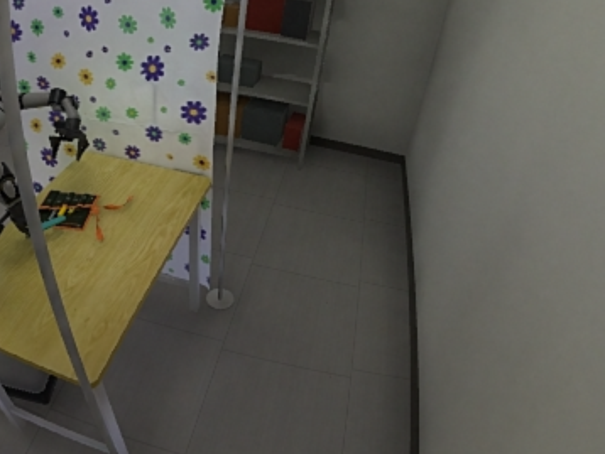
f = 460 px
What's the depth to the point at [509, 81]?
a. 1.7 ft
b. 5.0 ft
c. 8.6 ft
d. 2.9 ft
b
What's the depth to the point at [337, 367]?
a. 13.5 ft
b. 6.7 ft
b
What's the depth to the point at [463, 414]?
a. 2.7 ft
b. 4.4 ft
b
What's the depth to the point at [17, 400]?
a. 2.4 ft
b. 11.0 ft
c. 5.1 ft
c
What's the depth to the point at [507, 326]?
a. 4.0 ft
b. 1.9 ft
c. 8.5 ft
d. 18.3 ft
a
